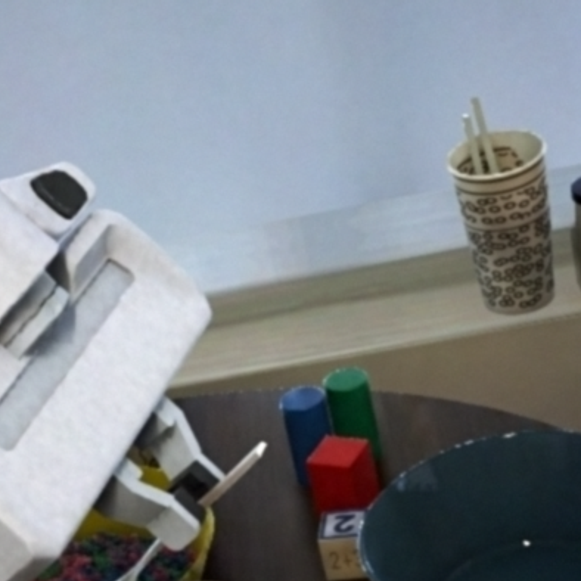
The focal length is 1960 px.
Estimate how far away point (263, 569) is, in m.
1.19
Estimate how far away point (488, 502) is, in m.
1.14
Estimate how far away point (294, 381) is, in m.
1.78
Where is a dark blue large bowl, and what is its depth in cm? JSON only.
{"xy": [518, 571], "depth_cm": 112.8}
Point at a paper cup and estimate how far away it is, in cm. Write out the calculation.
Pixel: (524, 249)
Opposite edges: (493, 131), (508, 315)
Size in pixels = sqrt((508 - 493)^2 + (315 - 131)^2) = 185 px
Physical size: about 16.5 cm
Depth = focal length * physical size / size in pixels = 1960 * 16.5 / 185 = 174.8 cm
